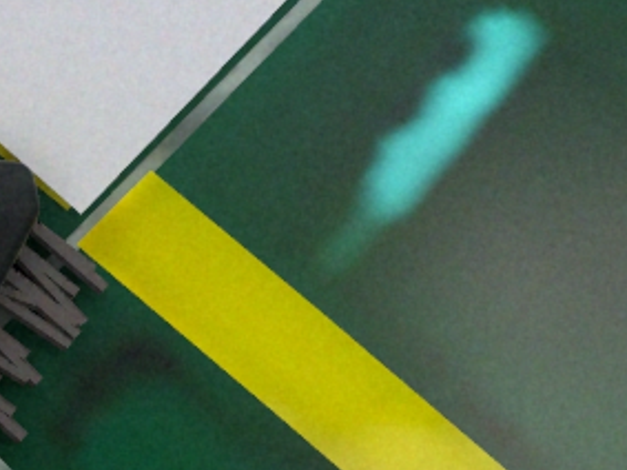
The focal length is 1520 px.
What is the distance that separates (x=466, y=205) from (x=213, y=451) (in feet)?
0.218

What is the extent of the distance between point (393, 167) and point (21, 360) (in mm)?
78

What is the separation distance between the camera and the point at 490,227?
0.286m

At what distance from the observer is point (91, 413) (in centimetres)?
26.1

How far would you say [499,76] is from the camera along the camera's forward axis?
0.293m

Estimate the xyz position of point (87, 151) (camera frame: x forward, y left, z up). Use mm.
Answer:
(268, 40, 15)

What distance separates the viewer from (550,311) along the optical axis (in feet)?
0.933

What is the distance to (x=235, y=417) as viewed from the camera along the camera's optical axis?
26.6 cm

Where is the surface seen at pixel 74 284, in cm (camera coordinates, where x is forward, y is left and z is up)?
(26.3, 4.1, -0.9)

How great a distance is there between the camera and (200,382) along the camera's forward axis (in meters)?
0.266

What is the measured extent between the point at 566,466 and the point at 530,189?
2.05 inches

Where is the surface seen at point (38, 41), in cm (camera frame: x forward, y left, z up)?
(27.1, 4.9, 3.5)

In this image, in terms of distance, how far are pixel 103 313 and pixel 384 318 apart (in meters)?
0.051

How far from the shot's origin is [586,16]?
300mm

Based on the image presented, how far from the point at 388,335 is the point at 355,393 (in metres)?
0.012

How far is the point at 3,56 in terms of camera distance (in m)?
0.269

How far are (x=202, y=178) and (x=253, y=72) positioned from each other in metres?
0.023

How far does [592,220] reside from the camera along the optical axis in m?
0.291
